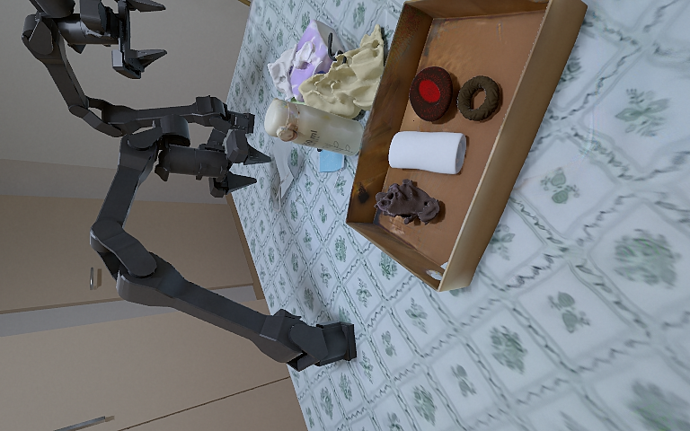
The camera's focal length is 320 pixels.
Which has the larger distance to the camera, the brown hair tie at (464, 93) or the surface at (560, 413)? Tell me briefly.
It would be the brown hair tie at (464, 93).

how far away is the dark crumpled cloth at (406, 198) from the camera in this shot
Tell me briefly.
Somewhere near 48.3 cm.

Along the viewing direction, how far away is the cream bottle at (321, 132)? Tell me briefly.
55.0 cm, roughly.

